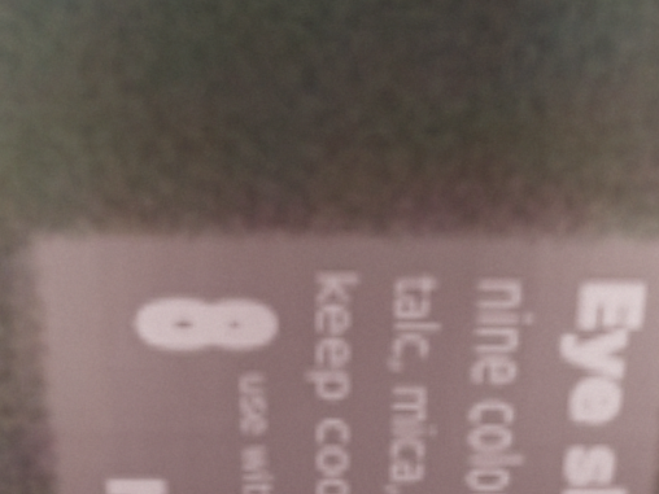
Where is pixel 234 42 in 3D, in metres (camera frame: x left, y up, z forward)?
(0.004, 0.009, 0.047)

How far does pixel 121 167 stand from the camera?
0.050 m

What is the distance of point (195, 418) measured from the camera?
0.177 ft

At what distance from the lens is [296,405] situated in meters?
0.054

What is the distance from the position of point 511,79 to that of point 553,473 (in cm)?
2.0

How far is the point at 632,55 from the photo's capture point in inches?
1.86

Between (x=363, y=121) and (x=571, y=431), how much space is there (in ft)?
0.060

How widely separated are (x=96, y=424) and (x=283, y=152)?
0.053 feet

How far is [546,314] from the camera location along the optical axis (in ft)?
0.170

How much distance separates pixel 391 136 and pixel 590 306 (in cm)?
1.2

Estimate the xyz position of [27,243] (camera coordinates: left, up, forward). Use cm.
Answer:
(1.3, 0.0, 5.1)

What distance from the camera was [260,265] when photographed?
5.1 centimetres

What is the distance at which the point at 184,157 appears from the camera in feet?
0.162

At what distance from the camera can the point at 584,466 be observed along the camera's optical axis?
5.5 cm

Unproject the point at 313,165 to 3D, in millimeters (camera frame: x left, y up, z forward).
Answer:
(1, 4, 49)

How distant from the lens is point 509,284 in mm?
51
